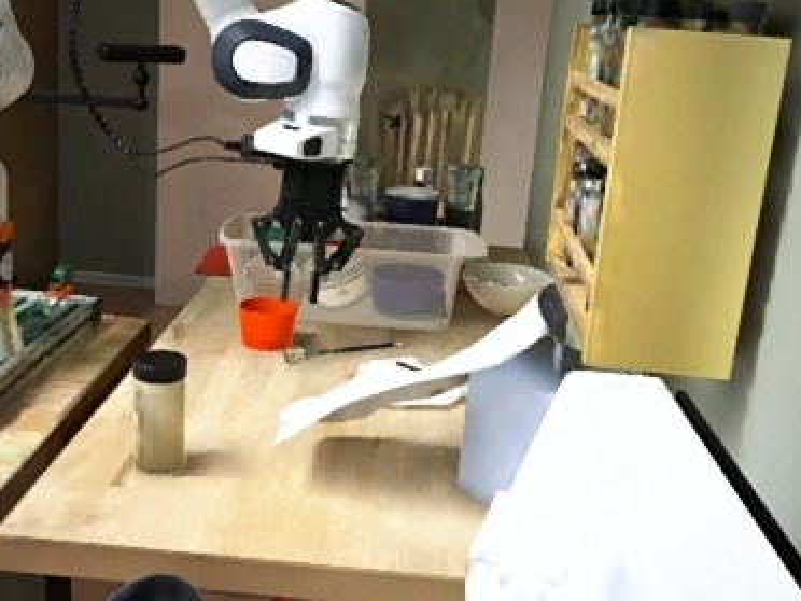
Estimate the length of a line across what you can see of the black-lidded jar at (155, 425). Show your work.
Physical size: about 4.5 cm
Edges: (133, 425), (184, 425)
Size in pixels = 184 - 133 = 51 px
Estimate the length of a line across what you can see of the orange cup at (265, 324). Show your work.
Physical size: about 6.9 cm
Edges: (239, 324), (294, 324)
Size in pixels = 294 - 239 = 55 px
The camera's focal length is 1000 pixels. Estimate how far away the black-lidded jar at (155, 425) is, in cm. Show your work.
Distance = focal length * physical size / size in pixels = 1000 * 4.5 / 51 = 88.2 cm
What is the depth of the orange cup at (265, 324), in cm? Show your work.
Distance = focal length * physical size / size in pixels = 1000 * 6.9 / 55 = 125.5 cm
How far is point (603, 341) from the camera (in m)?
0.679
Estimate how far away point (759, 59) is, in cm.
62.1
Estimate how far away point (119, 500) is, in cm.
86.0
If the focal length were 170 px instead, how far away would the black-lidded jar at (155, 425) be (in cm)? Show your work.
Distance = focal length * physical size / size in pixels = 170 * 4.5 / 51 = 15.0 cm
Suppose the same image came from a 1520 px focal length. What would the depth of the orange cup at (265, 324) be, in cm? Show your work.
Distance = focal length * physical size / size in pixels = 1520 * 6.9 / 55 = 190.7 cm
